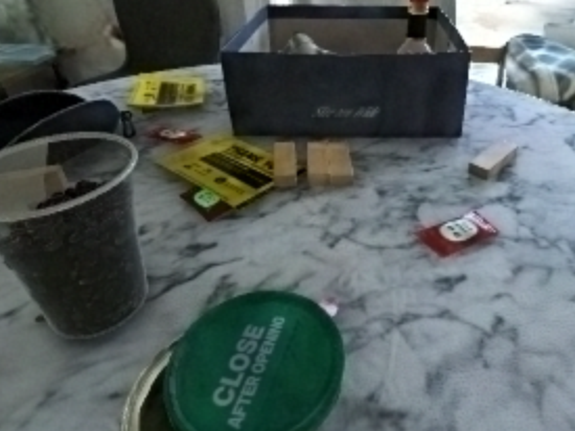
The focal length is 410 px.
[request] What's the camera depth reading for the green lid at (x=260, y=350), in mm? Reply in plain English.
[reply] Approximately 233 millimetres.
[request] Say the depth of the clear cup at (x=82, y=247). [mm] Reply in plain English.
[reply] Estimated at 289 millimetres.
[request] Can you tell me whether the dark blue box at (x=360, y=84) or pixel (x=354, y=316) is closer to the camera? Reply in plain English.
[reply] Pretty sure it's pixel (x=354, y=316).
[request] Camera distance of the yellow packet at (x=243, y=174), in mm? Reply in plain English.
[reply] The depth is 482 millimetres.
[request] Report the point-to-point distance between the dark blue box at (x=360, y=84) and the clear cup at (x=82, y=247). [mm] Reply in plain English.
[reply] Estimated: 333 millimetres.
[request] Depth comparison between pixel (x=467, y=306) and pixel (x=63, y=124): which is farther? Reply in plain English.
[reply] Pixel (x=63, y=124) is farther.
